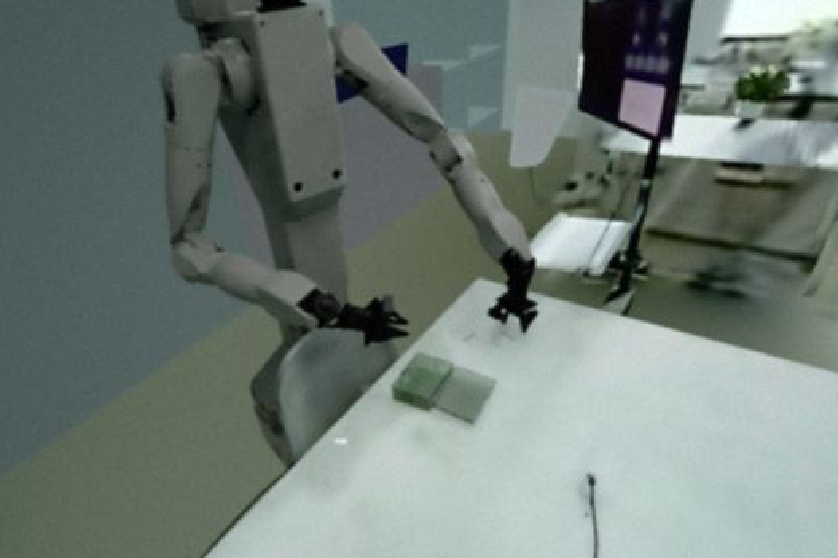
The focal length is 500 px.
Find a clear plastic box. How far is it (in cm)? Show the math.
Pixel: (429, 388)
Edge pixels: (400, 373), (484, 403)
Apparent size = sqrt((484 - 400)^2 + (403 - 373)^2) = 89 px
True size ≈ 23.9 cm
Distance from the camera = focal length * true size / apparent size = 500 * 23.9 / 89 = 134.3 cm
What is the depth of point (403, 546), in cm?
101.5
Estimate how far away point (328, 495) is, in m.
1.13
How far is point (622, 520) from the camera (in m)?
1.01
